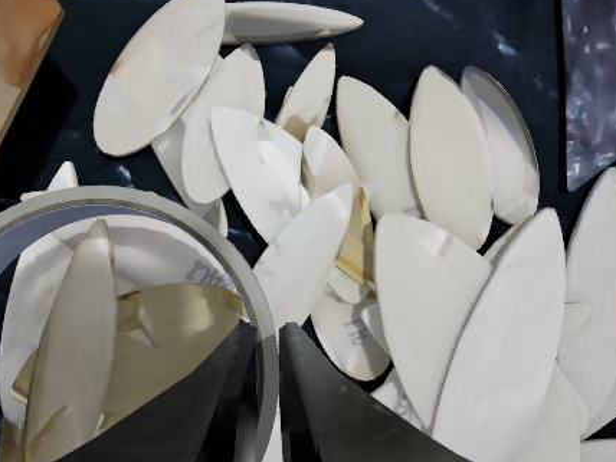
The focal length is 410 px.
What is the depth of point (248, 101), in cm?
18.2
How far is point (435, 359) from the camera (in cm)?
15.2
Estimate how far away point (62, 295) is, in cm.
14.4
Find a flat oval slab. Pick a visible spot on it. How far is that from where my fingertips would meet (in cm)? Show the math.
Where the fingertips would meet: pixel (265, 318), depth: about 10.3 cm
Flat oval slab: pixel (69, 323), depth: about 14.3 cm
Forward = object depth - fingertip depth = 14.3 - 10.3 = 4.0 cm
Right of the fingertips: about -6.8 cm
Down from the fingertips: about 1.3 cm
Distance = sqrt(forward^2 + right^2 + down^2) = sqrt(4.0^2 + (-6.8)^2 + 1.3^2) = 8.0 cm
